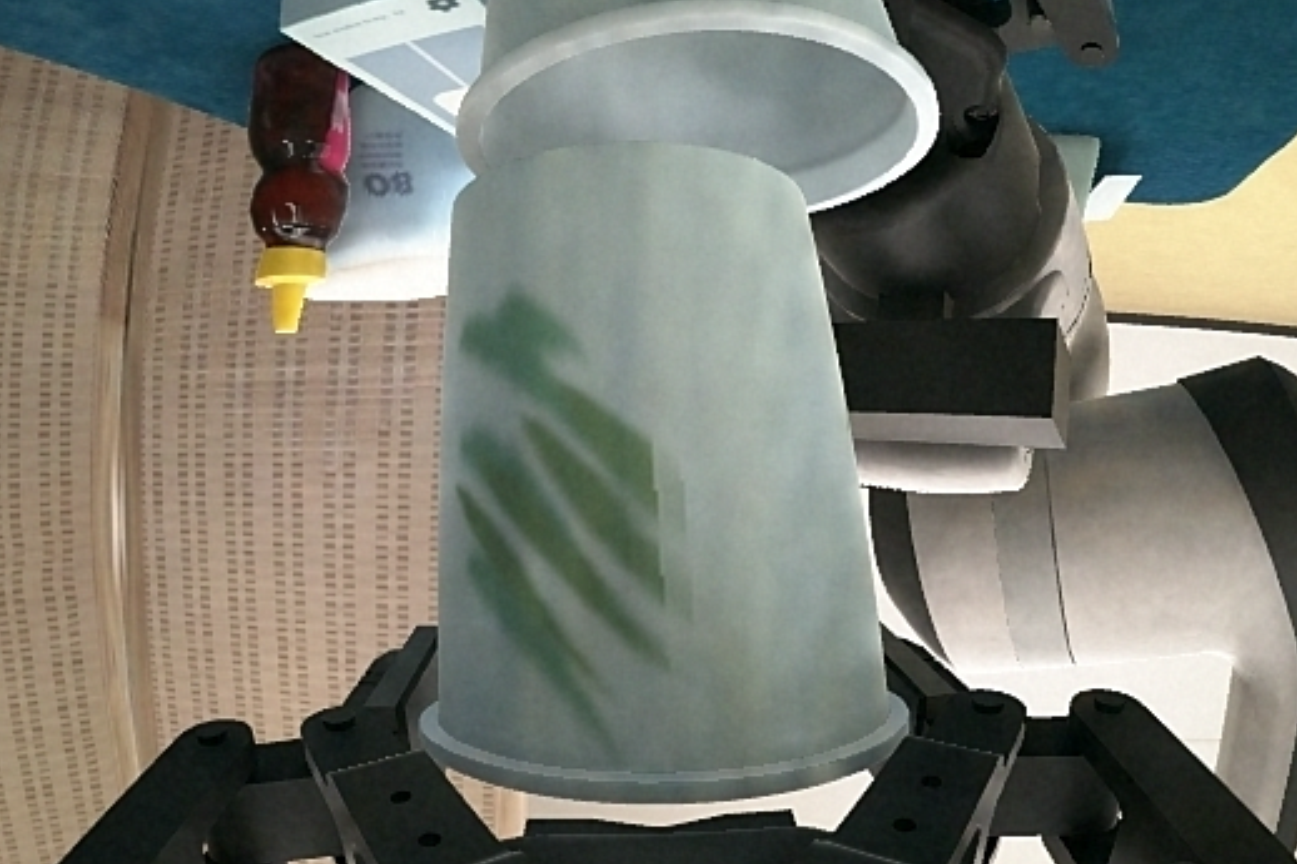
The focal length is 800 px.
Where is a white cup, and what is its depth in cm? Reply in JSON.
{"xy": [739, 622], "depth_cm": 8.9}
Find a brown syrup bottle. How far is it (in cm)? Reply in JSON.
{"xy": [306, 159], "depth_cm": 37.3}
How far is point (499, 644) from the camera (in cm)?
9.5
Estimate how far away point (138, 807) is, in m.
0.08
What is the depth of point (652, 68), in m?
0.15
